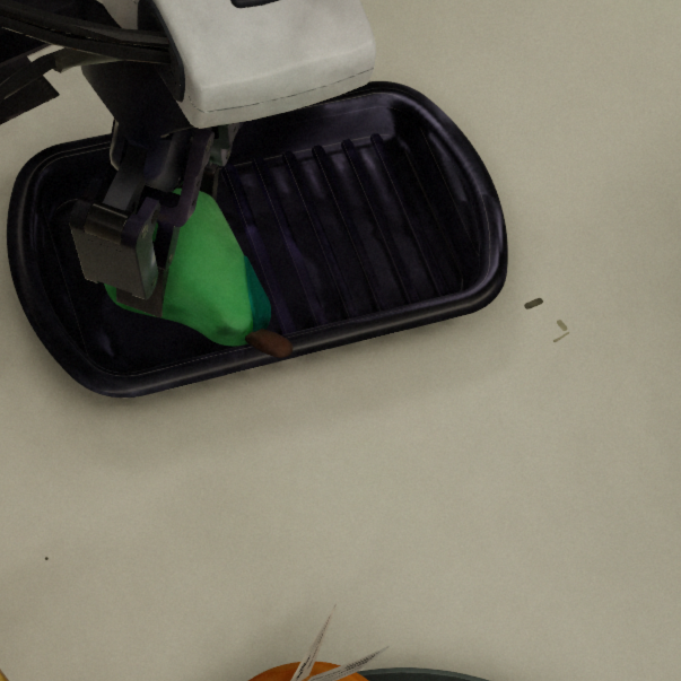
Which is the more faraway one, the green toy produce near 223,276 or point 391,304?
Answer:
point 391,304
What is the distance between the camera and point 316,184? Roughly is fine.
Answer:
79 centimeters
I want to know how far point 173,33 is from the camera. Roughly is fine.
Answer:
44 centimeters
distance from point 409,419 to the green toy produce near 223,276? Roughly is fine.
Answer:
16 centimeters
